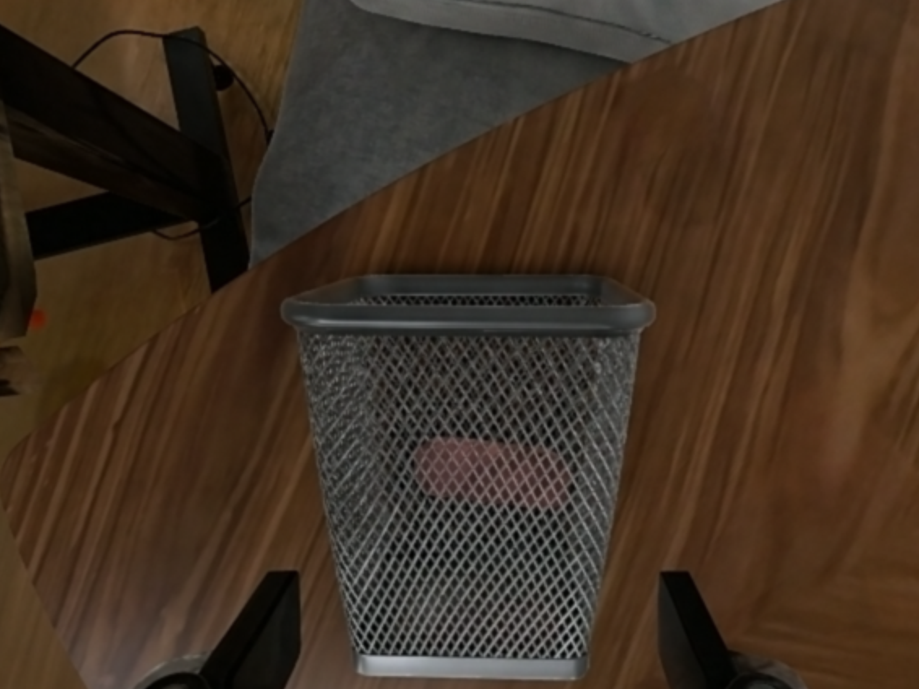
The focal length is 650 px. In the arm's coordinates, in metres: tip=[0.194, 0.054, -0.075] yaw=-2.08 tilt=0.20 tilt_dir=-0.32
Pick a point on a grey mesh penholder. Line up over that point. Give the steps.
Grey mesh penholder: pixel (543, 632)
Spot straight below the gripper: (481, 567)
Error right in the image ~ 0.018 m
Error up in the image ~ -0.030 m
Image right, in the arm's axes = (cos(yaw), sin(yaw)) = (cos(-2.08), sin(-2.08)) = (-0.487, -0.873)
Image up, in the arm's axes = (-sin(yaw), cos(yaw)) = (0.873, -0.487)
Move = error right * image right + error up * image up = 0.018 * (-0.487, -0.873) + (-0.030) * (0.873, -0.487) = (-0.035, -0.001) m
Target = tip + move = (0.194, 0.054) + (-0.035, -0.001) = (0.159, 0.053) m
Length of the move = sqrt((-0.035)**2 + (-0.001)**2) = 0.035 m
Lined up to begin with (within 0.02 m)? 0.035 >= 0.02, so no
